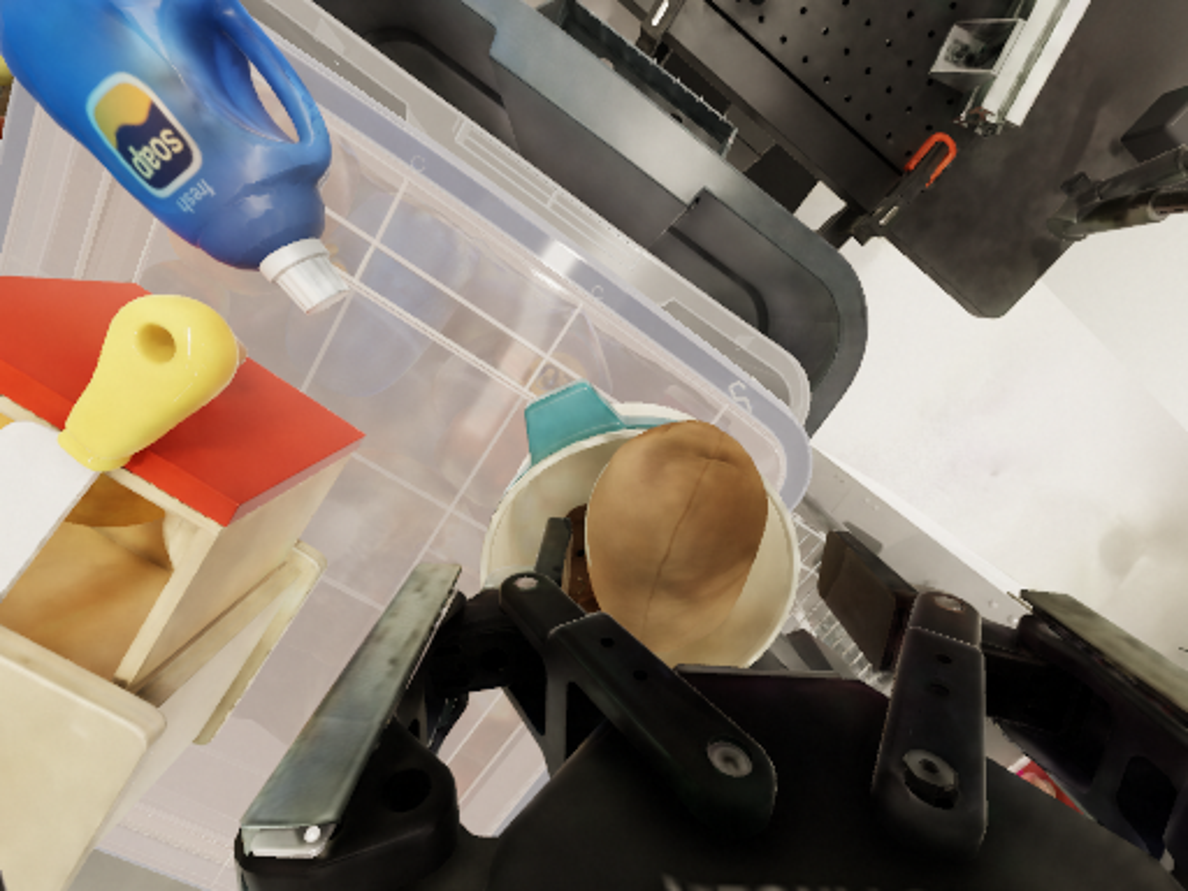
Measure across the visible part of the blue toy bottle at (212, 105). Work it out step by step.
Real size ≈ 7.2 cm
Endpoints: (130, 193), (273, 42)
Apparent size = √((273 − 130)² + (193 − 42)²) = 208 px
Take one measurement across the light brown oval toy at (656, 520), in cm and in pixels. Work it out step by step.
Real size ≈ 5.8 cm
Endpoints: (596, 480), (746, 580)
Apparent size = √((746 − 596)² + (580 − 480)²) = 180 px
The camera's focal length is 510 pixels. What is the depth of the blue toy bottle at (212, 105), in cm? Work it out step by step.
Distance = focal length × real size / apparent size = 510 × 7.2 / 208 = 17.7 cm
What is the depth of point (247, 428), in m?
0.18
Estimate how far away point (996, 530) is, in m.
1.38
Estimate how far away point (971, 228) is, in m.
0.49
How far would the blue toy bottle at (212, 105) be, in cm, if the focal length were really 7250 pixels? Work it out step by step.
Distance = focal length × real size / apparent size = 7250 × 7.2 / 208 = 251.0 cm
